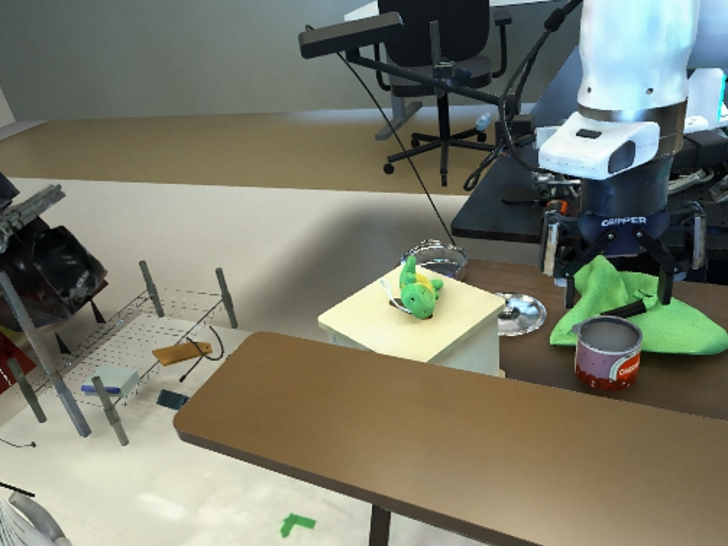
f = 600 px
Input: Tell which is farther away: the spot at pixel (492, 433) or the spot at pixel (282, 287).
Output: I think the spot at pixel (282, 287).
Input: What's the range from the camera to the spot at pixel (492, 426)?
Output: Its depth is about 48 cm.
Input: camera to the spot at pixel (167, 315) distance pls
Output: 232 cm from the camera.
Input: How far back from the lens is the spot at pixel (579, 74)?
Output: That's 163 cm.
Input: Are the camera and the spot at pixel (291, 265) more than 200 cm apart? Write 1 for yes and 0 for no.
Output: 1
